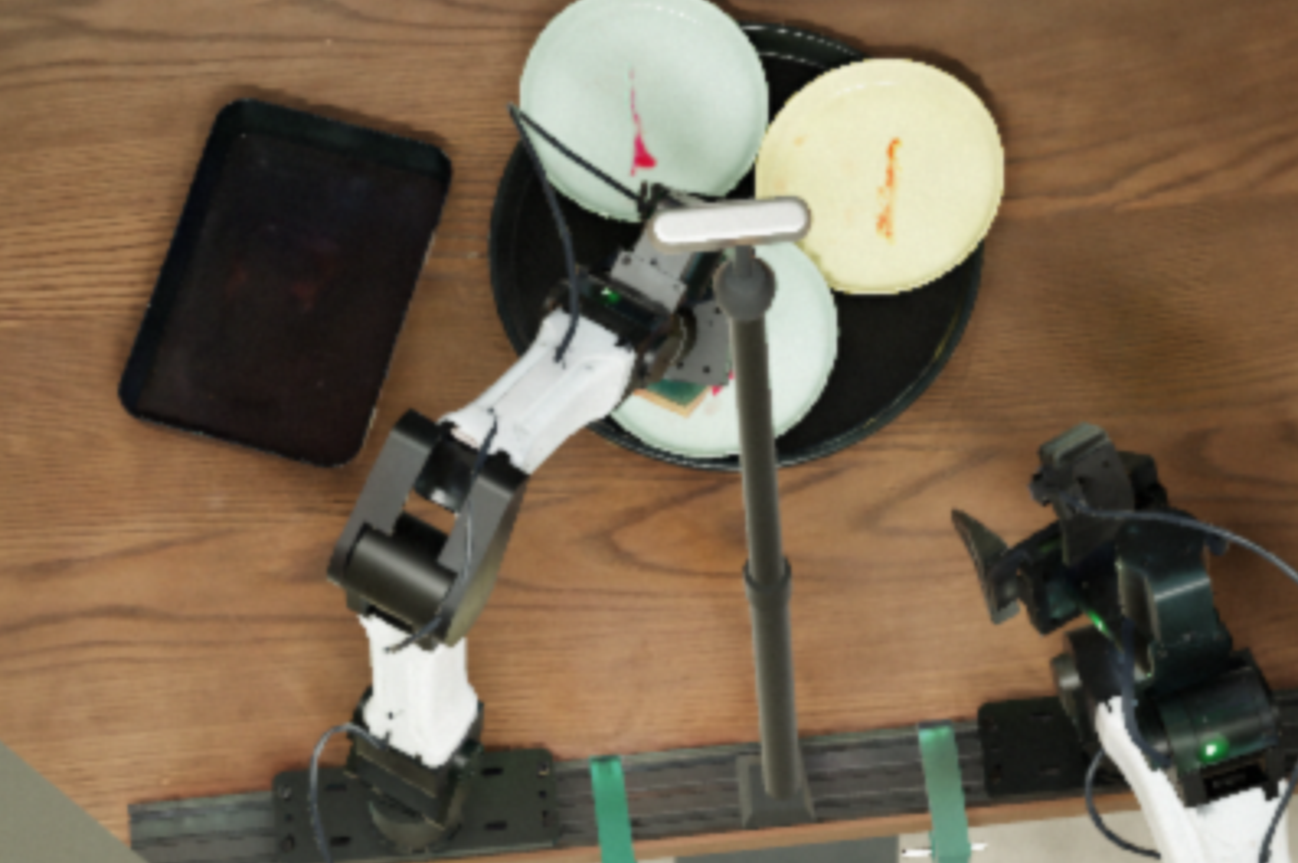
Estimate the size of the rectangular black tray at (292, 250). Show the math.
Actual size ≈ 26.4 cm
Edges: (229, 450), (341, 121)
Size in pixels = sqrt((341 - 229)^2 + (450 - 121)^2) = 348 px
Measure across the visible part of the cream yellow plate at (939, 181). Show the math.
Actual size ≈ 17.8 cm
Edges: (811, 84), (961, 261)
Size in pixels = sqrt((961 - 811)^2 + (261 - 84)^2) = 232 px
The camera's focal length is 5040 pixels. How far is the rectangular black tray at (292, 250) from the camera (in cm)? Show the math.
Distance from the camera = focal length * actual size / size in pixels = 5040 * 26.4 / 348 = 382.3 cm
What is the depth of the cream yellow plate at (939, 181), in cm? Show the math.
Distance from the camera = focal length * actual size / size in pixels = 5040 * 17.8 / 232 = 386.7 cm
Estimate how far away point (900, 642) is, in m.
3.589
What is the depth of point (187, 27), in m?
3.820
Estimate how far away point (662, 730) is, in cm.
357.6
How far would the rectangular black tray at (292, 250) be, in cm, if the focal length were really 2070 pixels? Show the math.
Distance from the camera = focal length * actual size / size in pixels = 2070 * 26.4 / 348 = 157.0 cm
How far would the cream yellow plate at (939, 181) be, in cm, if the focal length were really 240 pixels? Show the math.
Distance from the camera = focal length * actual size / size in pixels = 240 * 17.8 / 232 = 18.4 cm
